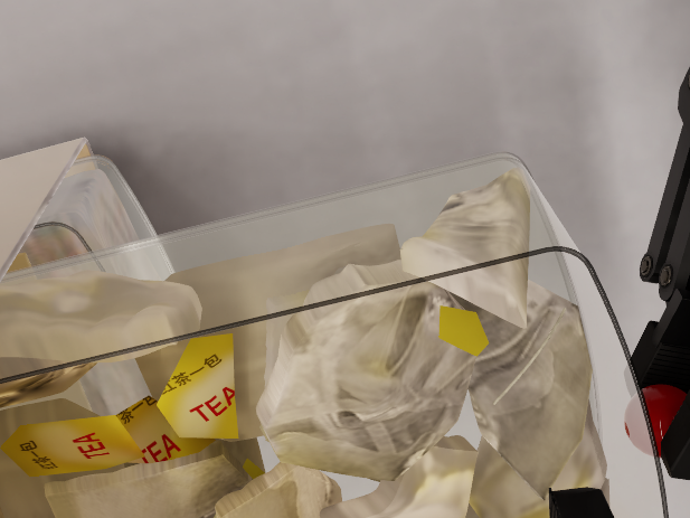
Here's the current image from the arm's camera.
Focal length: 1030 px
How far from the camera would you say the tea bag at (109, 438) is?
I'd say 22.1 cm.

Along the viewing direction, how far away is the point at (674, 365)?
About 23.2 cm from the camera.

In terms of distance from the camera, does the point at (302, 397) exceed the point at (52, 514)? (yes/no)
No.

please estimate depth for the point at (684, 367)
23.3 cm or so.

What is the distance between the camera and the point at (50, 489)?
24.5 cm, roughly.

I want to know how far the point at (18, 448) is from the camera.
It's 21.8 cm away.

